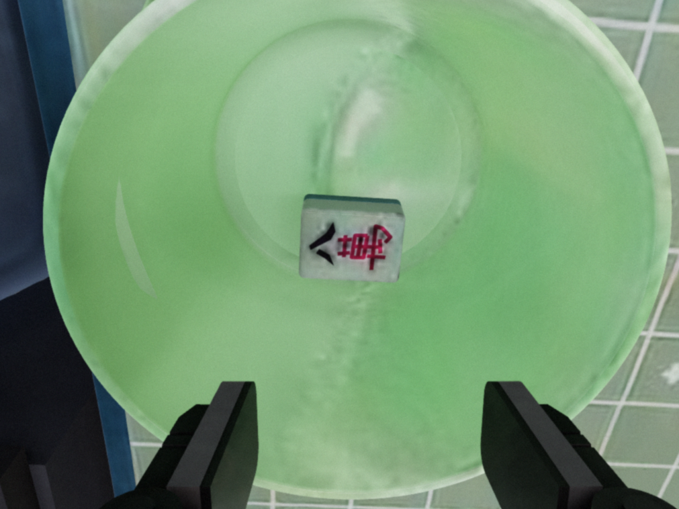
(1) Depth reading at the white mahjong tile near column 346, row 229? Give it in cm.
Solution: 21
(2) How far off is the spot at column 320, row 443 from whoever took this picture? Give it in cm.
Solution: 17
(3) Distance of the spot at column 347, row 507 from the lens? Give it in cm.
Solution: 32
(4) How far into the scene is the spot at column 530, row 1, counting from the camera? Give it in cm.
Solution: 9
(5) Estimate depth: the spot at column 529, row 420. Give it in cm.
Solution: 9
(6) Find which of the spot at column 383, row 430 and the spot at column 135, row 64 lies farther from the camera.
Solution: spot at column 383, row 430
(7) Estimate depth: the spot at column 606, row 477. Give it in cm.
Solution: 8
(8) Say how far the spot at column 383, row 430 is from the white mahjong tile near column 346, row 229. Give it in cm.
Solution: 8
